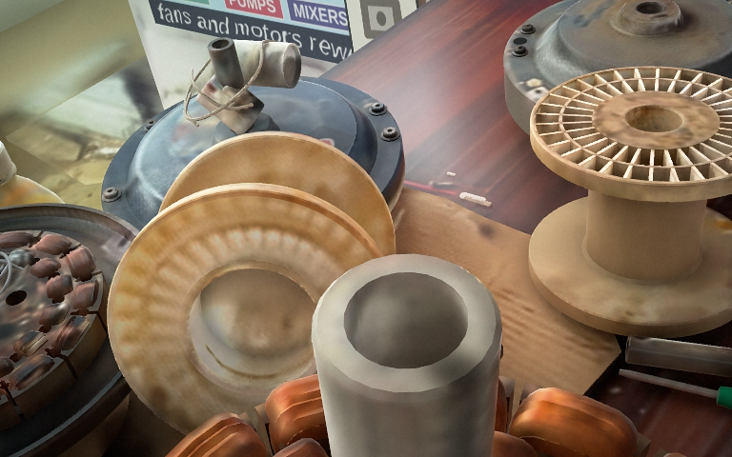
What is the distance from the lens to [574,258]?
47.4cm

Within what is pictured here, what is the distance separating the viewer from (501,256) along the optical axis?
498mm

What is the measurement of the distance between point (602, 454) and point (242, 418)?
0.225ft

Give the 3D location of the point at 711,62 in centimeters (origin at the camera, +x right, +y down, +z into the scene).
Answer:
(20.7, -10.0, 51.2)

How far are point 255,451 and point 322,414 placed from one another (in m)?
0.014

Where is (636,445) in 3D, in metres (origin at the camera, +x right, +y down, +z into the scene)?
(0.050, 0.040, 0.158)

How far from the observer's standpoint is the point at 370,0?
68.35 inches

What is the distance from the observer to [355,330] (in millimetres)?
72

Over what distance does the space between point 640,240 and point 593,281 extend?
0.035m

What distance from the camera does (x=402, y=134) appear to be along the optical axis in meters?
0.618

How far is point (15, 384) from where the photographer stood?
0.357 metres

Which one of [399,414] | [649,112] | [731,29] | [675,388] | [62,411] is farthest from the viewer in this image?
[731,29]

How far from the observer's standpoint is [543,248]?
1.594 ft

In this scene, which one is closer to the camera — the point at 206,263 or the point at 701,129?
the point at 206,263

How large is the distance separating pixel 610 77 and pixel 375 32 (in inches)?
53.14

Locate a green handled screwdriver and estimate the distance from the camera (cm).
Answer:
[721,397], 40.3 cm

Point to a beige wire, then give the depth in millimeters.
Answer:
(187, 115), 481 millimeters

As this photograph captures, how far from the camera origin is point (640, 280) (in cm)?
45.1

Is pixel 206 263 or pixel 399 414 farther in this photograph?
pixel 206 263
